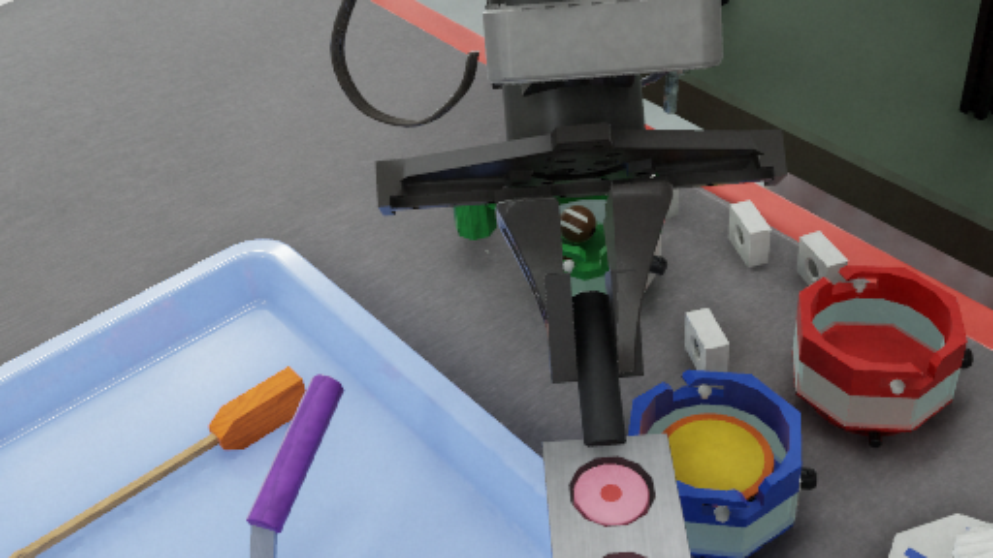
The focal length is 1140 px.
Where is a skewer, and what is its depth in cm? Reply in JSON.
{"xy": [241, 433], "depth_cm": 59.0}
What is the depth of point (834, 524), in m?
0.532
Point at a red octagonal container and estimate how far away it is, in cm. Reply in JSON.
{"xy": [904, 353], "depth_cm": 59.2}
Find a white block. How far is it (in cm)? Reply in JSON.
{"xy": [714, 345], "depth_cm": 59.2}
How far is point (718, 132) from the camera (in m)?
0.450
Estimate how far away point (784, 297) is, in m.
0.653
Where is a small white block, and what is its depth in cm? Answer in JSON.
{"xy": [741, 217], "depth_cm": 67.1}
